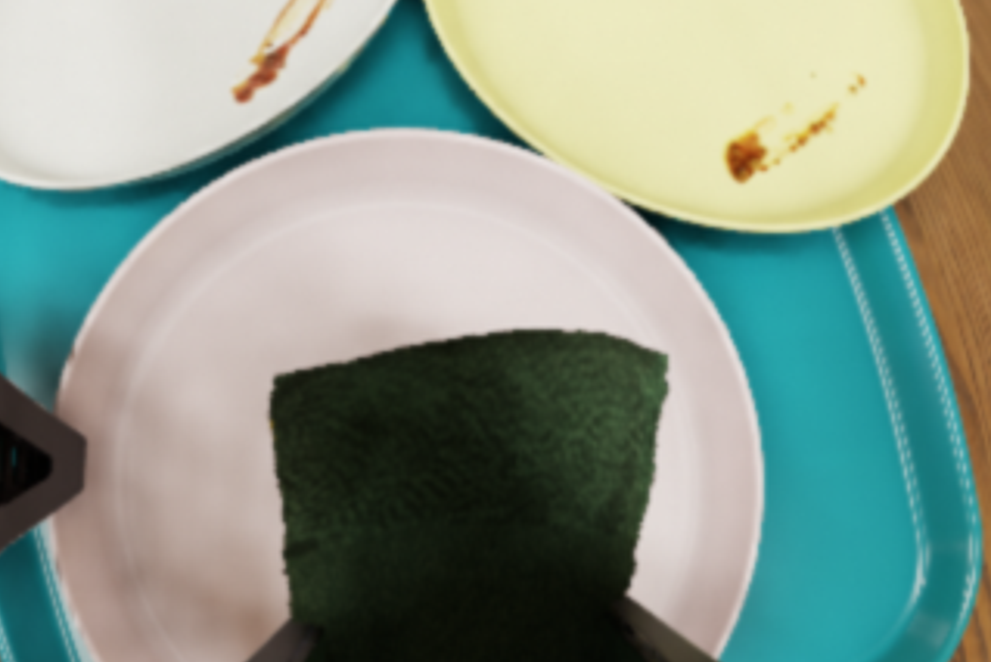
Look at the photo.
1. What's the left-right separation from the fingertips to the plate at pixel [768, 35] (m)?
right 0.104 m
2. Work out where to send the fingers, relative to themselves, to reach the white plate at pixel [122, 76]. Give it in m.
left 0.107 m, then up 0.095 m, then forward 0.128 m
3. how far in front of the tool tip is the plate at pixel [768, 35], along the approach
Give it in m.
roughly 0.122 m
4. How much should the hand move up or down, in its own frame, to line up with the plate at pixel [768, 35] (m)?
up 0.110 m
